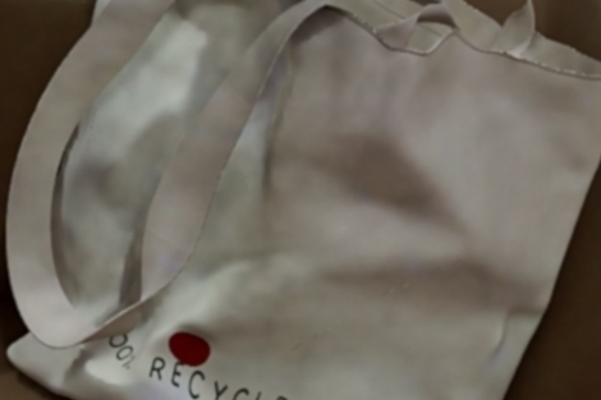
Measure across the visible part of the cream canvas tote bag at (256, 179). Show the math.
Real size ≈ 32.9 cm
Edge pixels: (44, 90), (548, 303)
Size in pixels = √((548 − 44)² + (303 − 90)²) = 547 px
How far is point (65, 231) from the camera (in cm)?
60.4
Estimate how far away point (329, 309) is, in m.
0.54
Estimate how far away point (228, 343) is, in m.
0.54
